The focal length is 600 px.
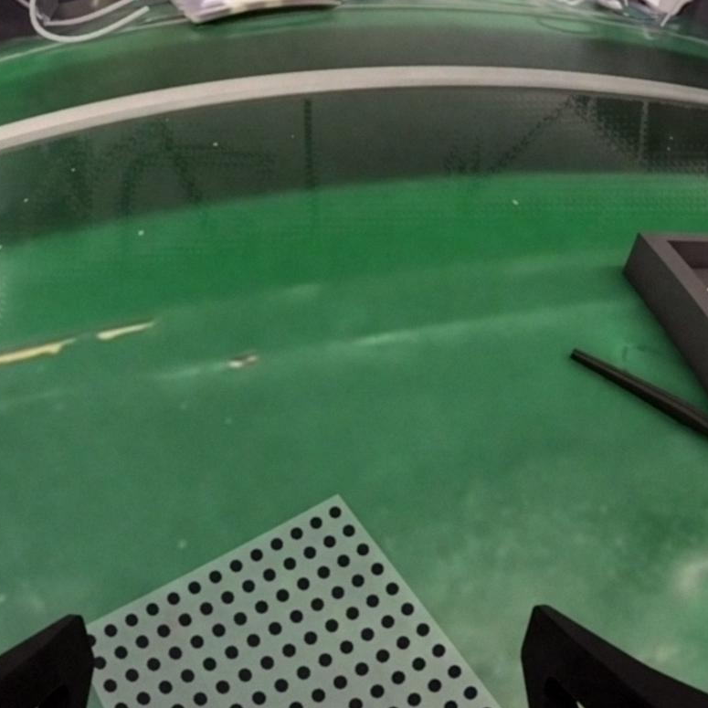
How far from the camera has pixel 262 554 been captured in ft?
0.724

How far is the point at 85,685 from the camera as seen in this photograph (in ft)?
0.319

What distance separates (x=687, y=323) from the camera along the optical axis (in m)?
0.316

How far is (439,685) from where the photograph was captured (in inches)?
7.41

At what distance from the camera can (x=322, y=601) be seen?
0.209 meters

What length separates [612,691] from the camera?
7.2 cm

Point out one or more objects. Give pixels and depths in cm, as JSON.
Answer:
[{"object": "dotted square sheet", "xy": [303, 617], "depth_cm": 20.5}]

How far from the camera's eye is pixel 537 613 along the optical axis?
4.07 inches

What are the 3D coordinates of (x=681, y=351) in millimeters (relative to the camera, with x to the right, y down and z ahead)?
(195, -7, 323)

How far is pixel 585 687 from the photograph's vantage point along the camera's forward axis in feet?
0.263

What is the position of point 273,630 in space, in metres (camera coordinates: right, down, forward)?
(-0.028, 0.100, 0.199)
